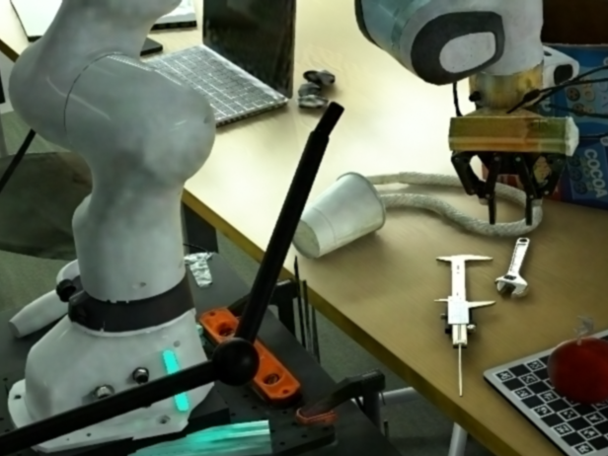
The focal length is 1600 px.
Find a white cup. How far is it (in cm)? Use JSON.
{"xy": [347, 220], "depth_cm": 208.1}
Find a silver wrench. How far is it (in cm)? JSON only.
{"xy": [517, 284], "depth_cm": 196.9}
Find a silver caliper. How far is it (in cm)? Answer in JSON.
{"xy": [462, 318], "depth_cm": 190.6}
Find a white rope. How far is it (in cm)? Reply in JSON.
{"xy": [464, 222], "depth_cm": 211.8}
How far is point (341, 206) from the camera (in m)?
2.082
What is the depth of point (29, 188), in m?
3.034
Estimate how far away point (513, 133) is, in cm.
180.2
